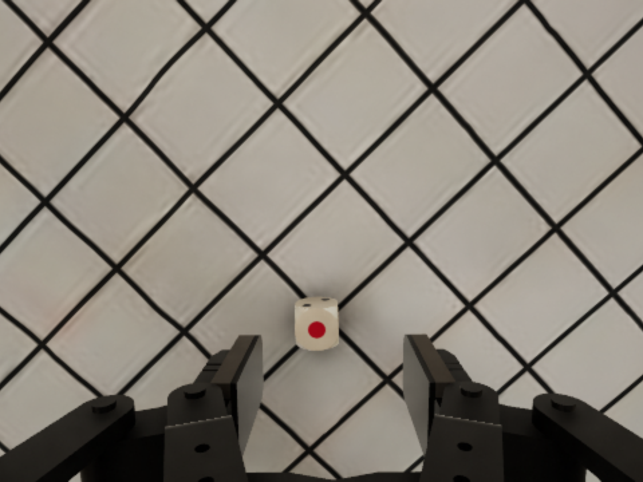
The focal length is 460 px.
How much distance separates the camera from the white die at pixel (320, 312)?
a. 386 mm b. 176 mm
b

How much distance separates the camera from the spot at (39, 204)?
a. 399 mm b. 188 mm
b

How much distance separates the camera from the spot at (153, 190)?
a. 450 mm b. 121 mm c. 187 mm d. 290 mm
c

How much distance separates the camera from the spot at (433, 226)?
a. 188 mm b. 112 mm
a

How much distance separates the camera from the spot at (611, 434)?
a. 89 mm b. 148 mm
a

How much distance separates the camera from the spot at (26, 320)?
a. 757 mm b. 386 mm c. 197 mm
c

